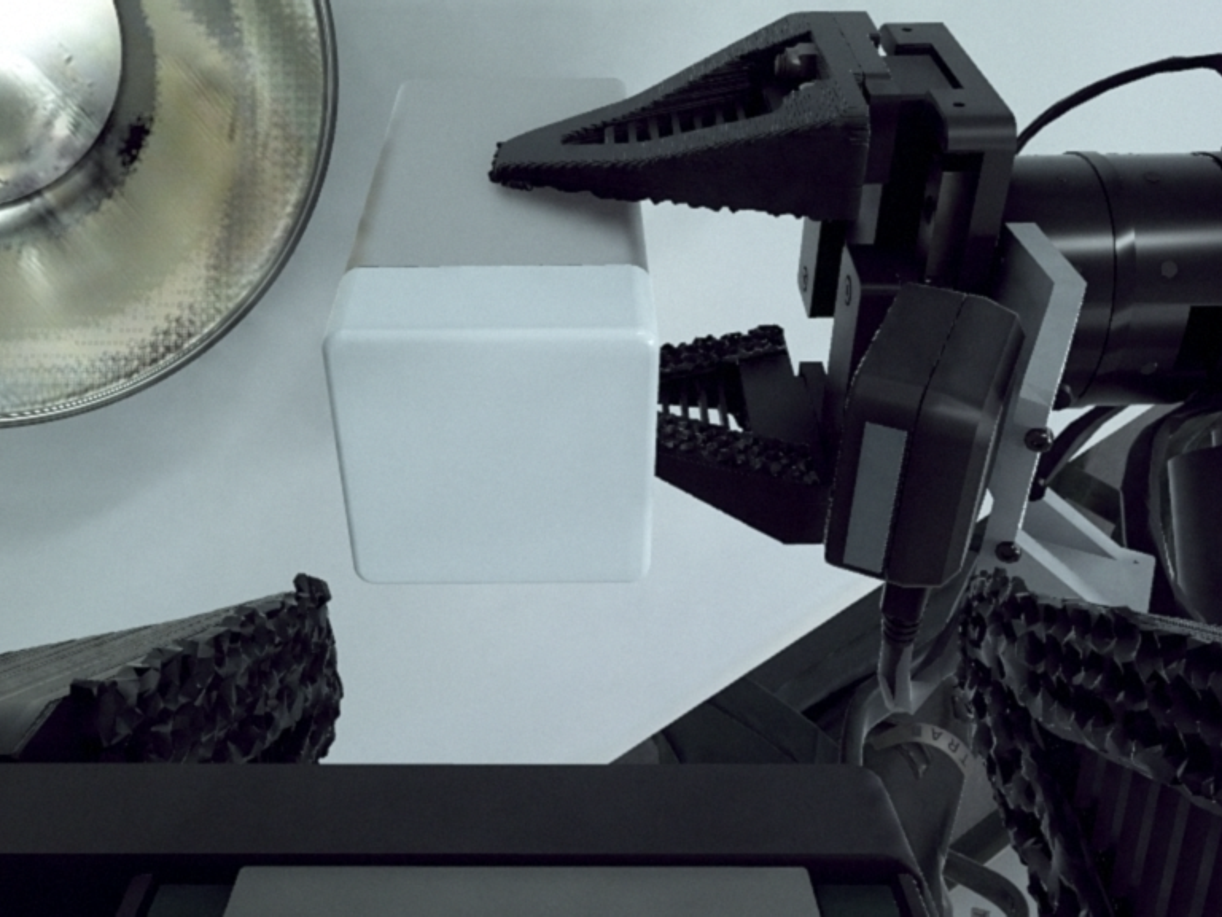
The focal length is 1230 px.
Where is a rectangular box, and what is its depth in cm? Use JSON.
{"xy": [436, 429], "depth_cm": 22.4}
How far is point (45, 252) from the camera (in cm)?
35.4
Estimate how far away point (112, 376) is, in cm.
33.6
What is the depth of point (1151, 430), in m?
0.270
